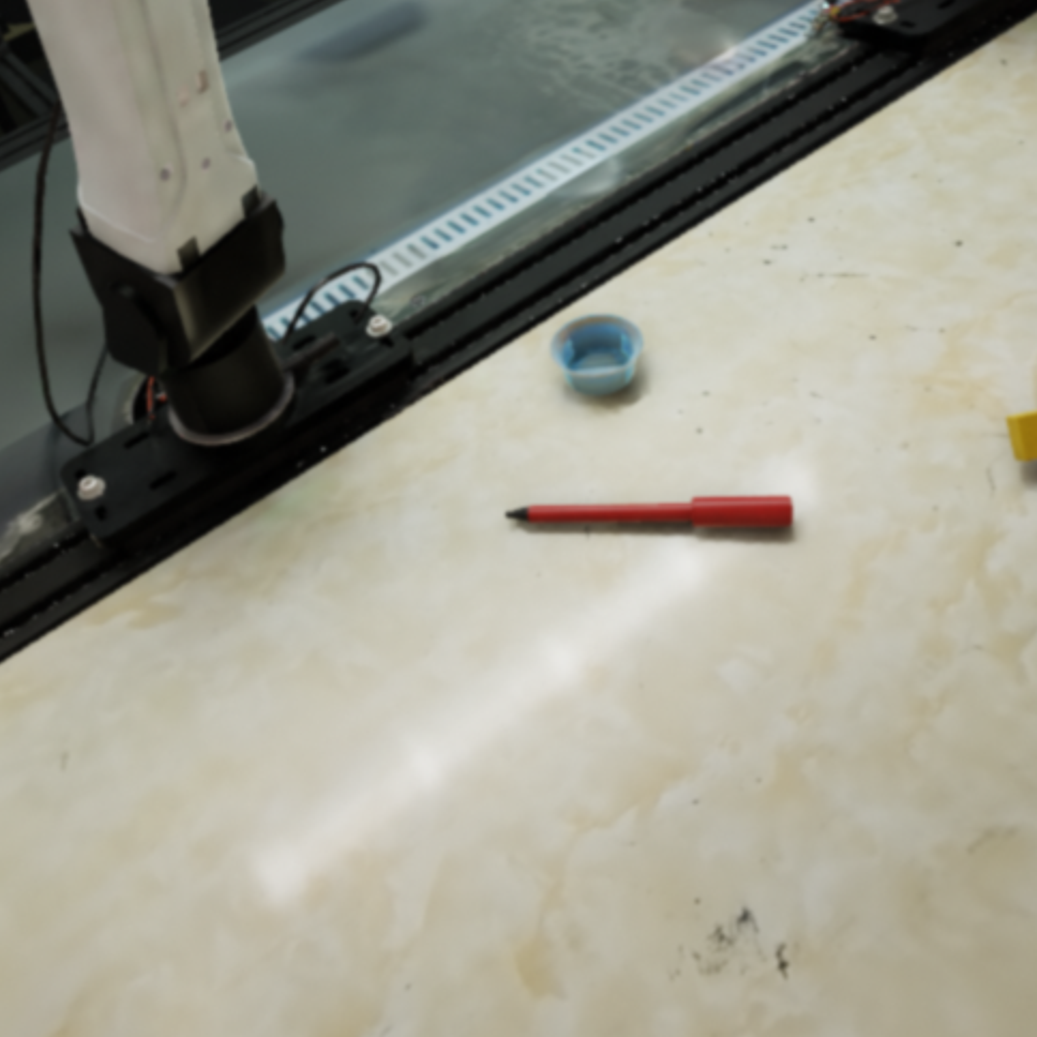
Any idea how wide the small blue container near x=583, y=348 is? Reply in plain English.

My estimate is 45 millimetres.

